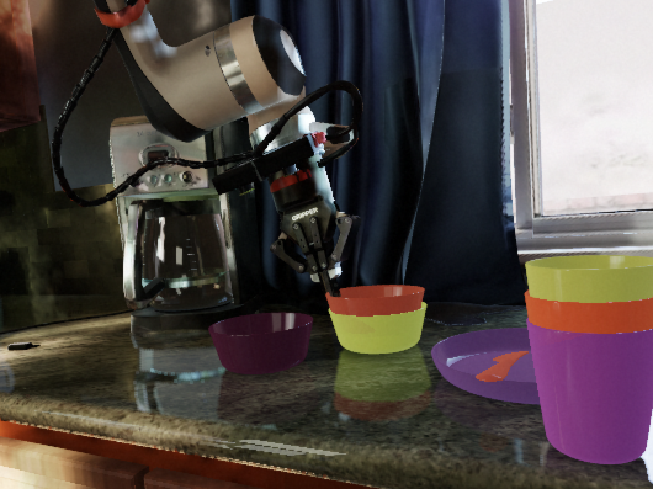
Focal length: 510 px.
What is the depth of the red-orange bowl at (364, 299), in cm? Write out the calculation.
Physical span ≈ 10.9 cm
Edge pixels: (329, 303), (422, 297)
Apparent span = √((422 − 329)² + (303 − 297)²) = 93 px
Distance from the camera = focal length × physical span / apparent span = 510 × 10.9 / 93 = 59.8 cm
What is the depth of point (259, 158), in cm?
56.0
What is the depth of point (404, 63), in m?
0.833
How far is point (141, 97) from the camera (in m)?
0.553
